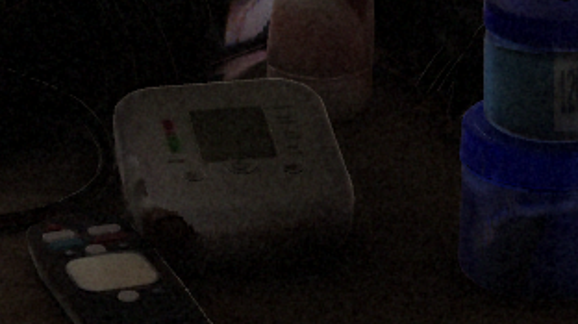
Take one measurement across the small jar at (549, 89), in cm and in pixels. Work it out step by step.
Real size ≈ 3.8 cm
Opposite edges: (547, 142), (552, 52)
Apparent size = √((552 - 547)² + (142 - 52)²) = 90 px
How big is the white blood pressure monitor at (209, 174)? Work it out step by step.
Real size ≈ 9.6 cm
Opposite edges: (122, 183), (344, 162)
Apparent size = √((344 - 122)² + (183 - 162)²) = 223 px
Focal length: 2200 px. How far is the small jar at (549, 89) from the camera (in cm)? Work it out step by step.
Depth = focal length × real size / apparent size = 2200 × 3.8 / 90 = 92.9 cm
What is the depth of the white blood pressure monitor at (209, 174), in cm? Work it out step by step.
Depth = focal length × real size / apparent size = 2200 × 9.6 / 223 = 94.7 cm
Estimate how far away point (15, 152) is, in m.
1.04
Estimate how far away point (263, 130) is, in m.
0.98
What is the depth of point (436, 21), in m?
1.10
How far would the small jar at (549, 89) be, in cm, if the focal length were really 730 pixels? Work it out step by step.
Depth = focal length × real size / apparent size = 730 × 3.8 / 90 = 30.8 cm
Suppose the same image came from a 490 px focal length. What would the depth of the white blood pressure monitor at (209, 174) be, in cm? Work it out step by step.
Depth = focal length × real size / apparent size = 490 × 9.6 / 223 = 21.1 cm
